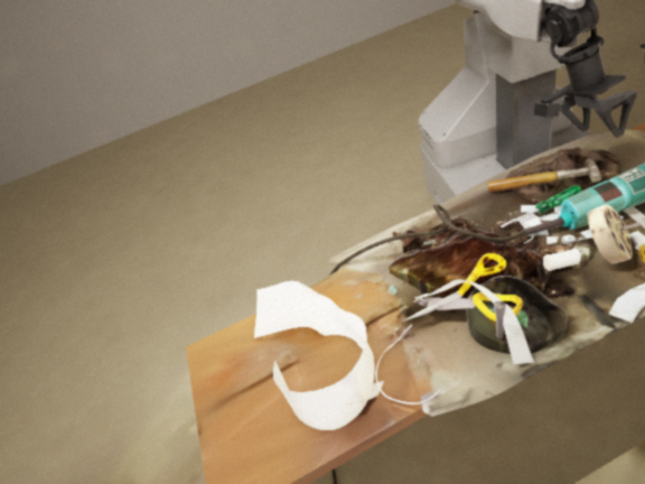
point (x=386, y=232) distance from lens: 1014 millimeters
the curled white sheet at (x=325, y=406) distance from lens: 653 millimeters
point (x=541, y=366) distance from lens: 628 millimeters
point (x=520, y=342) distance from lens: 645 millimeters
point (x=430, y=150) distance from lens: 1480 millimeters
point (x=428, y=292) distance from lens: 809 millimeters
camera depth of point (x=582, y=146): 1008 millimeters
